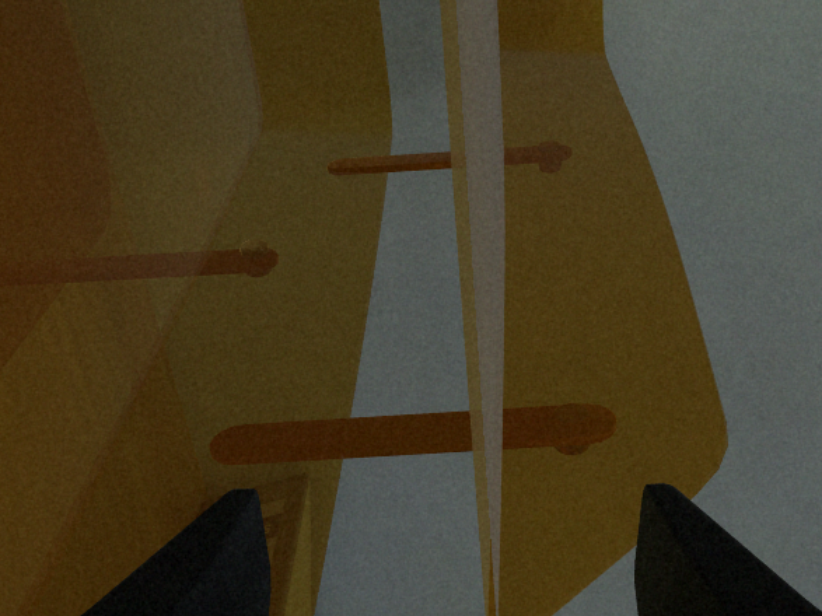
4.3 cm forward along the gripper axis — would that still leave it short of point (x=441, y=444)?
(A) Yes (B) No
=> (A) Yes
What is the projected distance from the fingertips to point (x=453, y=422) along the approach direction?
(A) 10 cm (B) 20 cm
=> (A) 10 cm
